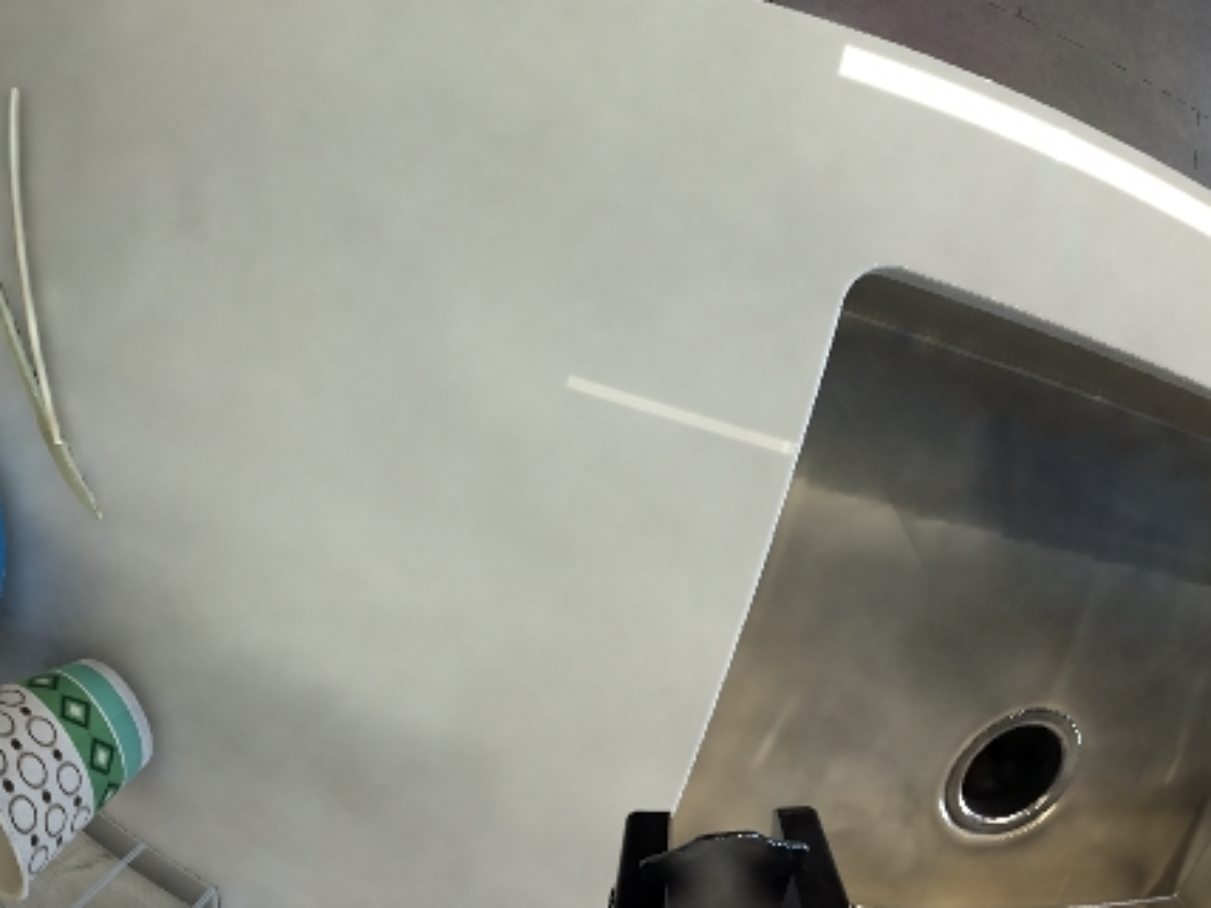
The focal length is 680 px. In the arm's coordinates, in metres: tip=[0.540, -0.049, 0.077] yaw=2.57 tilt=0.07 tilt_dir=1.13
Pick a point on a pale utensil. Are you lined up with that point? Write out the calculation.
Pale utensil: at (63, 465)
Going straight down, the gripper lands at: (699, 599)
Error right in the picture ≈ -0.295 m
Error up in the picture ≈ 0.035 m
Picture right, in the arm's axes = (cos(yaw), sin(yaw)) = (cos(2.57), sin(2.57)) = (-0.841, 0.541)
Picture up, in the arm's axes = (-sin(yaw), cos(yaw)) = (-0.541, -0.841)
Move = error right * picture right + error up * picture up = -0.295 * (-0.841, 0.541) + 0.035 * (-0.541, -0.841) = (0.229, -0.189) m
Target = tip + move = (0.540, -0.049) + (0.229, -0.189) = (0.769, -0.238) m
Distance to move = sqrt(0.229^2 + (-0.189)^2) = 0.297 m
Lined up (within 0.02 m)? 0.297 >= 0.02, so no
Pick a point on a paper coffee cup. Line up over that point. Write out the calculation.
Paper coffee cup: at (15, 731)
Going straight down, the gripper lands at: (699, 599)
Error right in the picture ≈ -0.271 m
Error up in the picture ≈ -0.063 m
Picture right, in the arm's axes = (cos(yaw), sin(yaw)) = (cos(2.57), sin(2.57)) = (-0.841, 0.541)
Picture up, in the arm's axes = (-sin(yaw), cos(yaw)) = (-0.541, -0.841)
Move = error right * picture right + error up * picture up = -0.271 * (-0.841, 0.541) + (-0.063) * (-0.541, -0.841) = (0.262, -0.094) m
Target = tip + move = (0.540, -0.049) + (0.262, -0.094) = (0.802, -0.143) m
Distance to move = sqrt(0.262^2 + (-0.094)^2) = 0.278 m
Lined up to begin with (within 0.02 m)? 0.278 >= 0.02, so no
